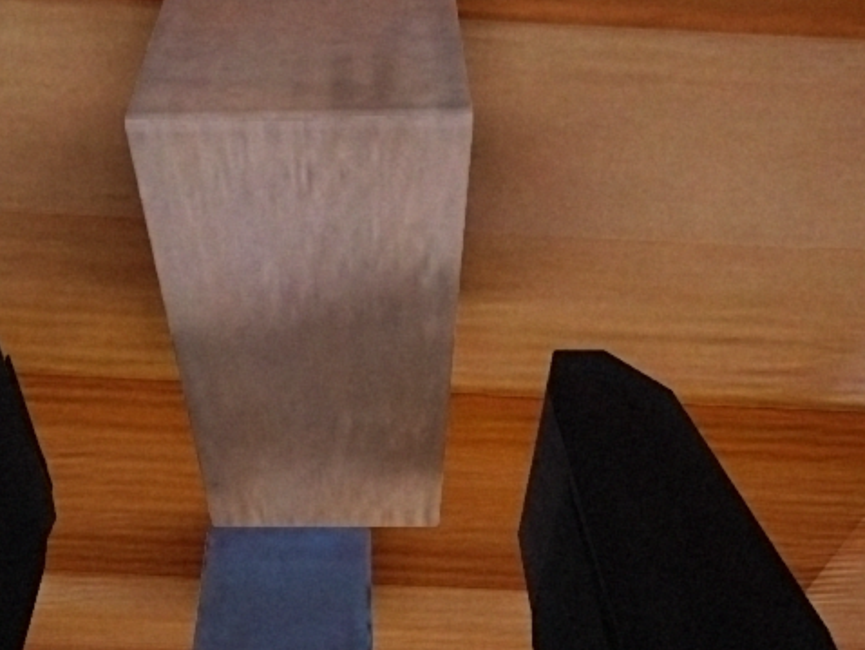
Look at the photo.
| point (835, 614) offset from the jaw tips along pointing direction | 3 cm. |
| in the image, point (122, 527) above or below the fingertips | Below. |
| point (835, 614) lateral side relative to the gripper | Right. |
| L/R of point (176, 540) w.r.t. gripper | Left. |
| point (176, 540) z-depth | 18 cm. |
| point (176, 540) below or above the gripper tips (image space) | Below. |
